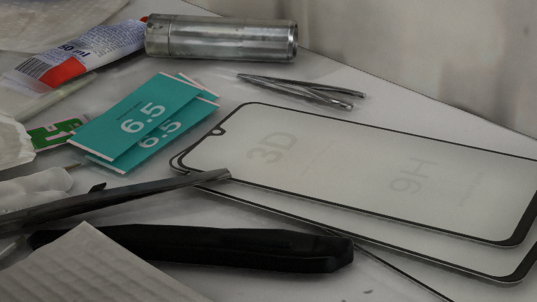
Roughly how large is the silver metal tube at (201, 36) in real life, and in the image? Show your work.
Real size ≈ 8.3 cm
Edges: (144, 34), (297, 41)
Size in the image = √((297 − 144)² + (41 − 34)²) = 153 px
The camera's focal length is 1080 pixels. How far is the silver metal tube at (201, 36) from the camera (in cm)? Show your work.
Depth = focal length × real size ÷ size in the image = 1080 × 8.3 ÷ 153 = 58.6 cm
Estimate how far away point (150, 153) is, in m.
0.491
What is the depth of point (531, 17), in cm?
49.4
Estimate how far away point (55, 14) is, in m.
0.649
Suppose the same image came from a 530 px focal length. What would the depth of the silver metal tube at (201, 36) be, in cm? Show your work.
Depth = focal length × real size ÷ size in the image = 530 × 8.3 ÷ 153 = 28.8 cm
